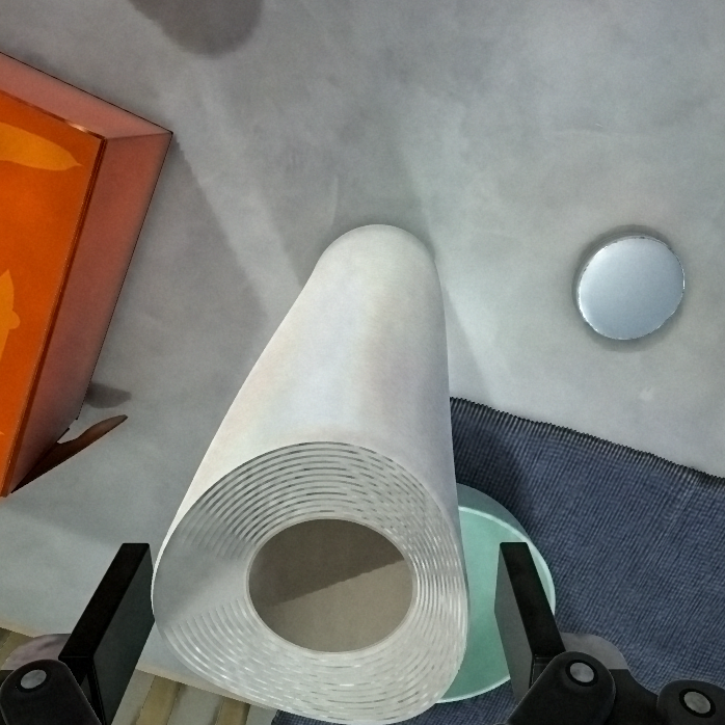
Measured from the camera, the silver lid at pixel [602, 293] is 38.6 cm away.
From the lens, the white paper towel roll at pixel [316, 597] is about 17.8 cm away.
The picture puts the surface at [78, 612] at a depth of 49.8 cm.
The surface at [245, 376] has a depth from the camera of 42.6 cm.
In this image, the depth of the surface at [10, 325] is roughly 30.8 cm.
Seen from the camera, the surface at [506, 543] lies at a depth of 16.0 cm.
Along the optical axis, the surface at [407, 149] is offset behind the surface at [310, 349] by 17.7 cm.
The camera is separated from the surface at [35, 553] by 47.9 cm.
